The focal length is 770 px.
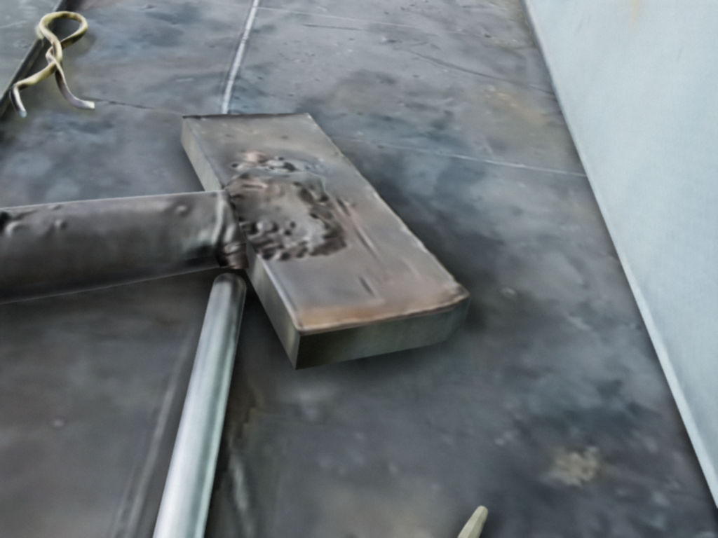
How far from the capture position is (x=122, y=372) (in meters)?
0.19

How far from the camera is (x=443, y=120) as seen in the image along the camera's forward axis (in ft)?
1.05

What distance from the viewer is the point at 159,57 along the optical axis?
0.33m

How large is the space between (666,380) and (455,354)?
0.06 metres

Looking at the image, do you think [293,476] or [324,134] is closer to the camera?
[293,476]

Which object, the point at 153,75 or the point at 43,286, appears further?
the point at 153,75

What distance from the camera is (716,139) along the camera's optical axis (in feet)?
0.68

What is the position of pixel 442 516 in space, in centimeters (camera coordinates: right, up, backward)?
(1.8, -5.4, -16.8)

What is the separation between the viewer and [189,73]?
32.1cm

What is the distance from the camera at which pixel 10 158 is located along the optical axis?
9.91 inches

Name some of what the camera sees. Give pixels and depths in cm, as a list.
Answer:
- rusty welded hammer (282,223): 21.2 cm
- silver metal rod (182,512): 14.8 cm

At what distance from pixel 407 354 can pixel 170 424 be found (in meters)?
0.07

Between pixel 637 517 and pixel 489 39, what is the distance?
0.29 m

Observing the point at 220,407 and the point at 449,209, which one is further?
the point at 449,209

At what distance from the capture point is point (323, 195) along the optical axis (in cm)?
23.0

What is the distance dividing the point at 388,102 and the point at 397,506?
20.0cm

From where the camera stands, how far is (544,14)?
397mm

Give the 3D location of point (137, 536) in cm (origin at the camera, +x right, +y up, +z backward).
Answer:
(-4.4, -5.3, -15.3)
